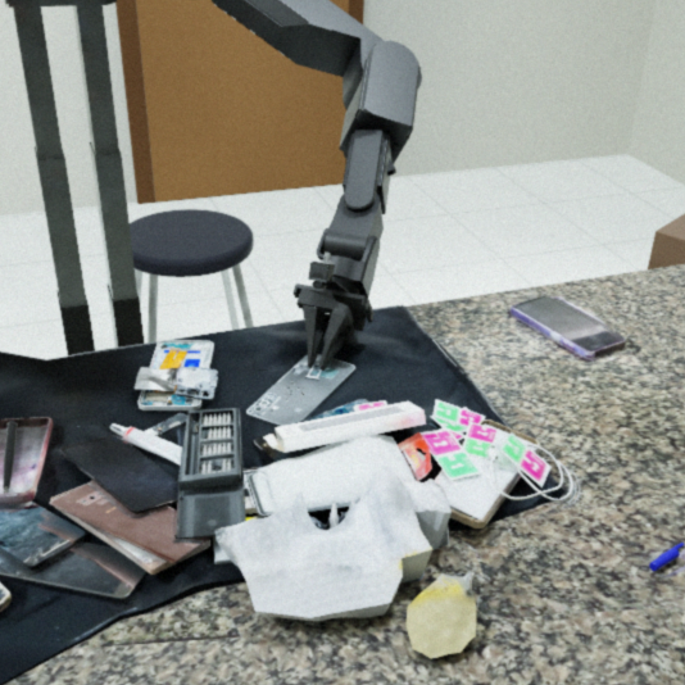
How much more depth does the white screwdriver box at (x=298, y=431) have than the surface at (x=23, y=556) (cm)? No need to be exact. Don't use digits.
fourteen centimetres

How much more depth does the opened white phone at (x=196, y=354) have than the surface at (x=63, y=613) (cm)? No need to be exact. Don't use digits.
forty centimetres

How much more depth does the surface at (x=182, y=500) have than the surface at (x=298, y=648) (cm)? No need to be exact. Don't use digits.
fourteen centimetres

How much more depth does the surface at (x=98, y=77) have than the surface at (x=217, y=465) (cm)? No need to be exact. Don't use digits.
fifty-five centimetres

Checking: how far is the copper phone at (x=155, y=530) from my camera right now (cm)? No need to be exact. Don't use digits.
ninety centimetres

